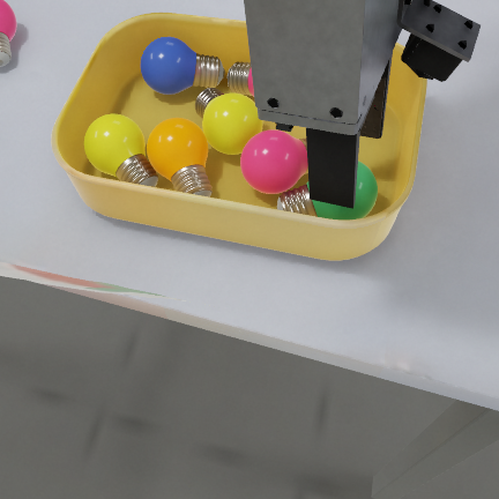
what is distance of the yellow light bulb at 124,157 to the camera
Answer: The z-distance from the camera to the yellow light bulb at 124,157 is 38.8 cm.
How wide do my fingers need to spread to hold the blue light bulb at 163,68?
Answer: The width across the blue light bulb at 163,68 works out to 3.6 cm.
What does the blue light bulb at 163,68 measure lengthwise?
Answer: Based on the photo, the length of the blue light bulb at 163,68 is estimated at 6.3 cm.
